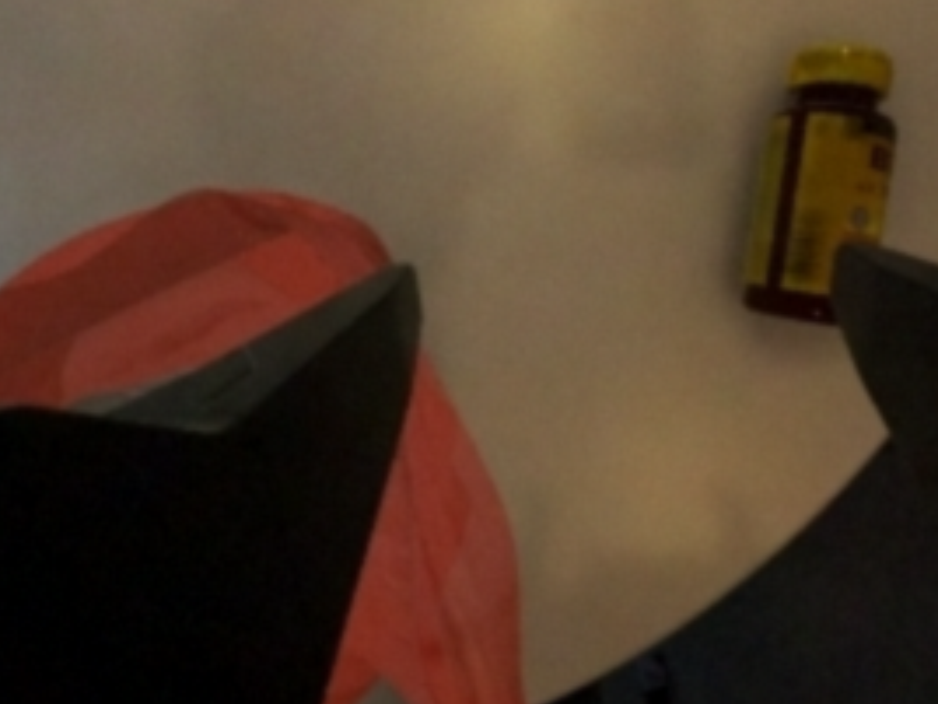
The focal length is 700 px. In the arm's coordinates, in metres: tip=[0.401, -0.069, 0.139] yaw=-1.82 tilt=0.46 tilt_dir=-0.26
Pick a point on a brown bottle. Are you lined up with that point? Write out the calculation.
Brown bottle: pixel (806, 190)
Where the gripper would land: (584, 273)
Error right in the picture: about 0.085 m
Error up in the picture: about 0.028 m
Picture right, in the arm's axes = (cos(yaw), sin(yaw)) = (cos(-1.82), sin(-1.82)) = (-0.247, -0.969)
Picture up, in the arm's axes = (-sin(yaw), cos(yaw)) = (0.969, -0.247)
Move = error right * picture right + error up * picture up = 0.085 * (-0.247, -0.969) + 0.028 * (0.969, -0.247) = (0.006, -0.089) m
Target = tip + move = (0.401, -0.069) + (0.006, -0.089) = (0.407, -0.158) m
Length of the move = sqrt(0.006^2 + (-0.089)^2) = 0.089 m
Lined up (within 0.02 m)? 0.089 >= 0.02, so no
